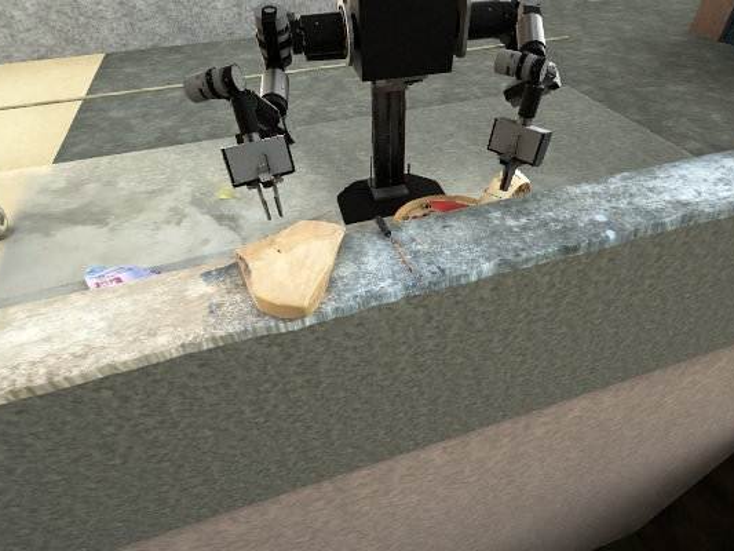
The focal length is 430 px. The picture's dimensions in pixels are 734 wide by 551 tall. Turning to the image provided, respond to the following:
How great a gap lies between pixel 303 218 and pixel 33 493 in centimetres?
174.2

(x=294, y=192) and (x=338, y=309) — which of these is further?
(x=294, y=192)

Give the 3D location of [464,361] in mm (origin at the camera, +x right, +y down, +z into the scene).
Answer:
(296, 261, 1291)

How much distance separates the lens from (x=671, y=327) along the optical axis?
5.151 feet

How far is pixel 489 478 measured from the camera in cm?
210.6

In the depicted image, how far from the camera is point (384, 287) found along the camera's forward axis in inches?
39.84

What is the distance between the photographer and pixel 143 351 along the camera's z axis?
0.91 metres

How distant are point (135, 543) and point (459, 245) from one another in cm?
143.0

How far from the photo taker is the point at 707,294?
1.48m

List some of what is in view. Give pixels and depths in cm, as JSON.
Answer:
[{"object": "tan stone", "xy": [295, 280], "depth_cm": 95.8}]

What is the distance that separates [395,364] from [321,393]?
0.22 metres

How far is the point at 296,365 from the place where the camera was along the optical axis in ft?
3.50

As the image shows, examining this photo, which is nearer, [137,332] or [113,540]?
[137,332]

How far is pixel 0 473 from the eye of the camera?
1007 mm

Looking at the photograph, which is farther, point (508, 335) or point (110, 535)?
point (110, 535)

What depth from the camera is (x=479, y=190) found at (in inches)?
105.13

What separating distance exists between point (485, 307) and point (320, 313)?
455mm

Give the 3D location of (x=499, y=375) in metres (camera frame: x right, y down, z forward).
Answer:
(0.440, 0.333, 1.416)
